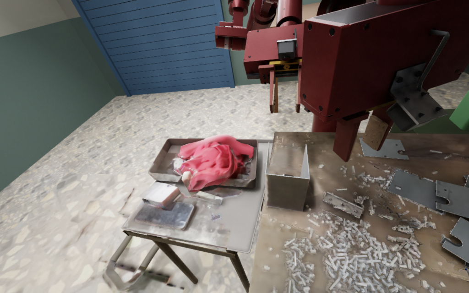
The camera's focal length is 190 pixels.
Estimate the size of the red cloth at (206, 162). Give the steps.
True size ≈ 24.9 cm
Edge pixels: (180, 171), (253, 148)
Size in pixels = √((253 - 180)² + (171 - 148)²) = 77 px
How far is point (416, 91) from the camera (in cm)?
16.1
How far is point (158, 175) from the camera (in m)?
0.606
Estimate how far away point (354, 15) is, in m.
0.134
